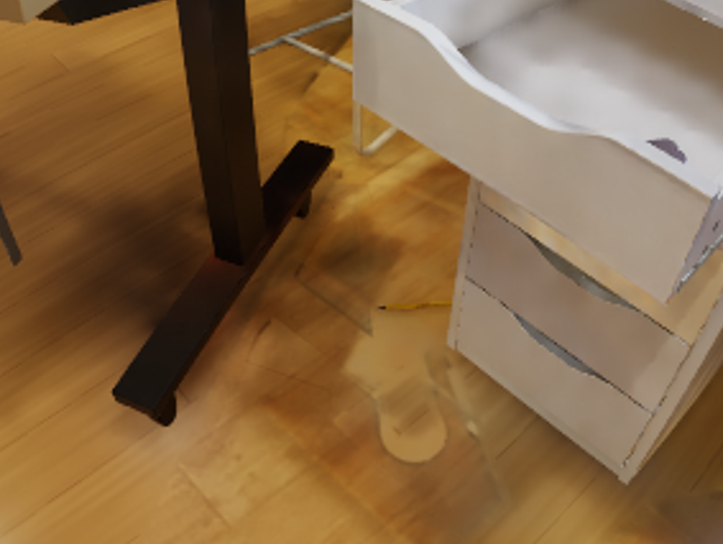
Depth reading at the spot at 392,113? [centimeters]
60.5

Which one is closer to the lens, the lowest desk drawer at 507,343 or the spot at 616,19, in this image?
spot at 616,19

How far away does the spot at 632,294 sit from the point where this was shot? [centimeters]
79.6

Estimate the camera's range to the spot at 599,52. [centimeters]
68.3

